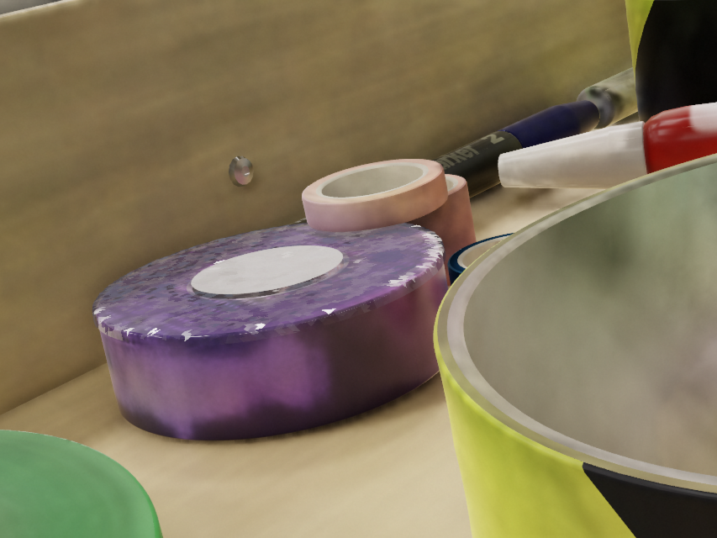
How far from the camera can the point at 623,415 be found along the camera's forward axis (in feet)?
0.473

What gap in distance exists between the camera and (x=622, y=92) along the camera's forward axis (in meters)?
0.424

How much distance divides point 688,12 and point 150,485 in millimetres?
216

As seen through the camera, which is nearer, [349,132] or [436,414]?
[436,414]

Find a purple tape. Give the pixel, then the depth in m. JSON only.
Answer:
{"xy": [286, 289], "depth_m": 0.239}

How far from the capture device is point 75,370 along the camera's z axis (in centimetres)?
28.0

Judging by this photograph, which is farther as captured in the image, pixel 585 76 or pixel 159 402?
pixel 585 76

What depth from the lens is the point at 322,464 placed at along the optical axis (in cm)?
21.4

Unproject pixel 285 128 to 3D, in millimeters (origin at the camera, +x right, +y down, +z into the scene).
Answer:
(-19, -37, 325)

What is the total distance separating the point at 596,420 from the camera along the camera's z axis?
0.142m

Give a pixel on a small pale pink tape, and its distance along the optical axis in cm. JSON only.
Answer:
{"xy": [408, 179], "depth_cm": 29.6}

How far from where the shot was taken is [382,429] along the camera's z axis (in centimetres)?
22.4

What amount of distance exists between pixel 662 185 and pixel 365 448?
9.3 centimetres

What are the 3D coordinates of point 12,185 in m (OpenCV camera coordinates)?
(-0.074, -0.018, 0.265)

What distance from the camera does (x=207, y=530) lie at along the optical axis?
198 mm

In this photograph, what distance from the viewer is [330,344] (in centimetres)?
22.4

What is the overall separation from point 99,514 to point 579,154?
21.3 cm

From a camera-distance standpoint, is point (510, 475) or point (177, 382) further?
point (177, 382)

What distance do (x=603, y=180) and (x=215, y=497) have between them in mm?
165
